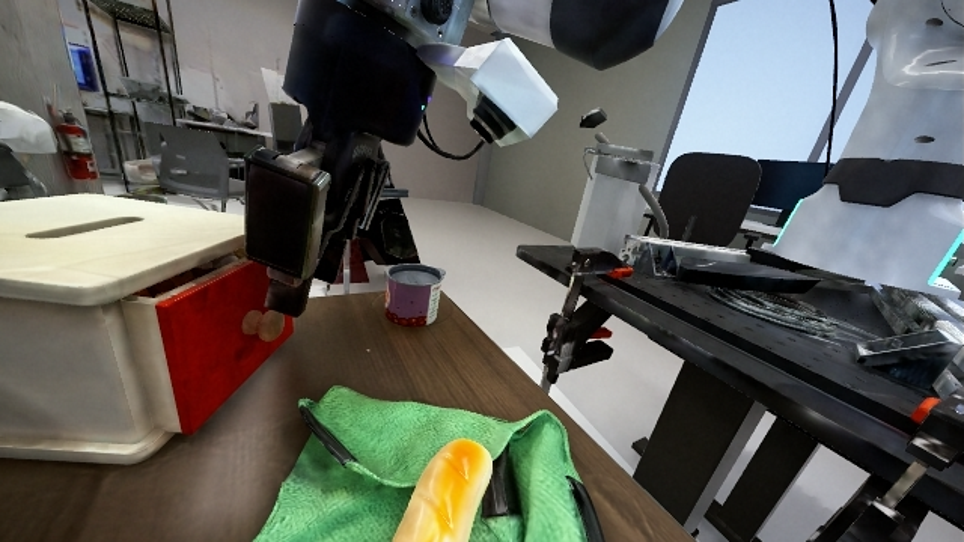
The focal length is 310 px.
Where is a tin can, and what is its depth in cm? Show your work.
Location: (405, 300)
Opposite edges: (385, 294), (439, 296)
Span in the image = sqrt((439 - 385)^2 + (296 - 294)^2) = 54 px
True span: about 6.0 cm
Distance = focal length * true span / span in the image = 310 * 6.0 / 54 = 34.4 cm
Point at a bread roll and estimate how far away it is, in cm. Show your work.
Location: (458, 494)
Opposite edges: (417, 484), (477, 510)
Span in the image = sqrt((477 - 417)^2 + (510 - 484)^2) = 65 px
True span: about 3.2 cm
Distance = focal length * true span / span in the image = 310 * 3.2 / 65 = 15.3 cm
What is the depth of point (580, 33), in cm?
19.4
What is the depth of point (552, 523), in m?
0.168
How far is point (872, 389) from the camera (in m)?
0.235
